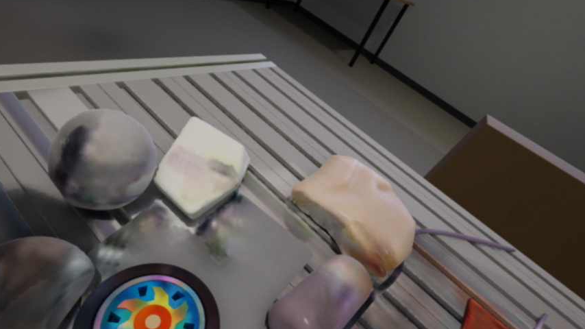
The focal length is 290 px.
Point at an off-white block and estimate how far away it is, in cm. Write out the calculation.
Location: (197, 181)
Edge pixels: (169, 149), (231, 191)
Size in pixels = √((231 − 169)² + (191 − 149)²) = 75 px
Physical size ≈ 6.0 cm
Depth = focal length × physical size / size in pixels = 290 × 6.0 / 75 = 23.2 cm
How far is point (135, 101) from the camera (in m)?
0.326
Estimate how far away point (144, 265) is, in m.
0.163
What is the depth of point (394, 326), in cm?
23.8
